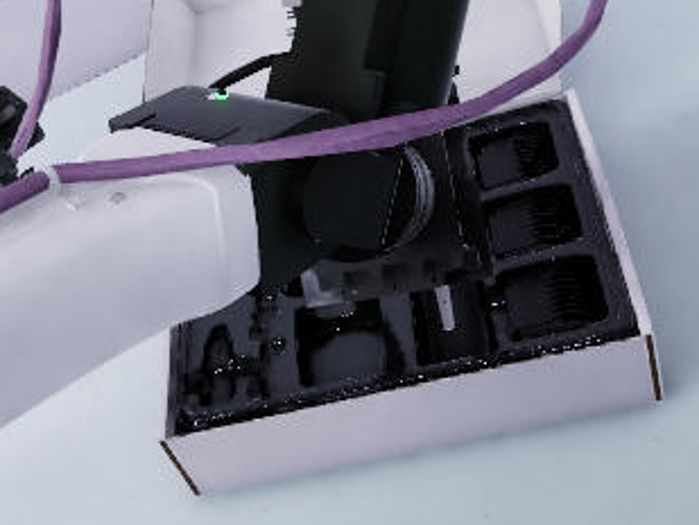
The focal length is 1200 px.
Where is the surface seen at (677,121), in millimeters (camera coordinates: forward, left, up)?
(815, -216, 94)

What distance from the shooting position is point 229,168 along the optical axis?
39.1 centimetres

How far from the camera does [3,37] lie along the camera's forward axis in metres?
1.074

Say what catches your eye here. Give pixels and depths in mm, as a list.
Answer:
- white cardboard box (505, 403): 662 mm
- comb attachment (519, 227): 721 mm

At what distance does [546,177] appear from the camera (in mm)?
734

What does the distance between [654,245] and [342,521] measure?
0.840ft

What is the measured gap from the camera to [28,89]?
1.115 metres

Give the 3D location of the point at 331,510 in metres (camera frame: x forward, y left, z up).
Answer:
(0.681, 0.011, -0.141)

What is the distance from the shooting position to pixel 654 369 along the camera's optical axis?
0.647 m

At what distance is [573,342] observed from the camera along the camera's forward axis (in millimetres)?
642

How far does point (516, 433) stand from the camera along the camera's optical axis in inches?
26.87

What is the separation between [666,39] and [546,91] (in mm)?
148

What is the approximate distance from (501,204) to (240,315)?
172 mm

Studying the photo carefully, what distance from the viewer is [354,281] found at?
0.599m
